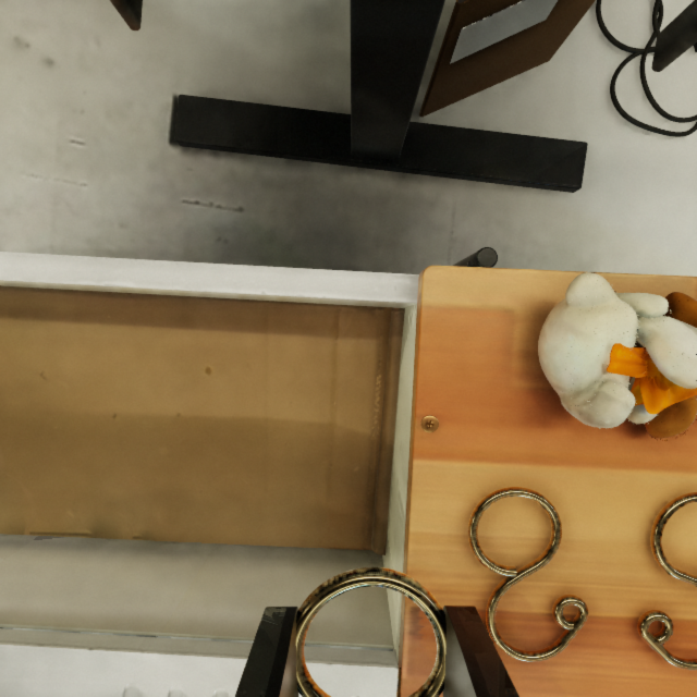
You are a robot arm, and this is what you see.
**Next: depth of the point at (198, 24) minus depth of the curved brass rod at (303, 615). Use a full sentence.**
How much farther the point at (198, 24) is than the curved brass rod at (303, 615) from the camera: 0.645 m.

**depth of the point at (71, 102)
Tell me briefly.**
The point at (71, 102) sits 0.757 m from the camera.

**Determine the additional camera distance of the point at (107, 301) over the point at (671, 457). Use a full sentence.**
The point at (107, 301) is more remote from the camera than the point at (671, 457) by 0.077 m.

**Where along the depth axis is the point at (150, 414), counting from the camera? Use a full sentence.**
In this image, the depth of the point at (150, 414) is roughly 0.290 m.

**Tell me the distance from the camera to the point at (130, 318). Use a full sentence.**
The distance from the camera to the point at (130, 318) is 0.276 m.

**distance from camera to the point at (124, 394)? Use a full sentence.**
The distance from the camera to the point at (124, 394) is 0.288 m.

